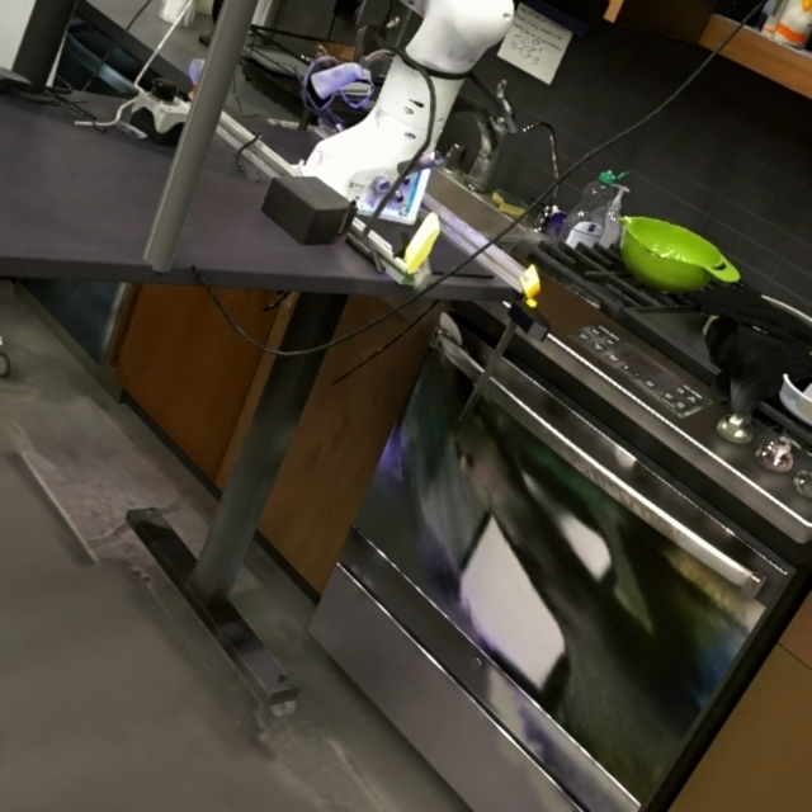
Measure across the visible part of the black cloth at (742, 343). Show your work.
True size ≈ 17.0 cm
Edges: (709, 356), (802, 321)
Apparent size = √((802 − 709)² + (356 − 321)²) = 99 px
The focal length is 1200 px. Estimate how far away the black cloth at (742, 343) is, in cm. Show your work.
Distance = focal length × true size ÷ apparent size = 1200 × 17.0 ÷ 99 = 206.1 cm
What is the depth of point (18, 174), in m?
1.451
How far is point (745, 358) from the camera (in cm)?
185.5
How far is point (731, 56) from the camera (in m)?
2.154
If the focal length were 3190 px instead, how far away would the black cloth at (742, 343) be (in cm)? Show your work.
Distance = focal length × true size ÷ apparent size = 3190 × 17.0 ÷ 99 = 547.8 cm
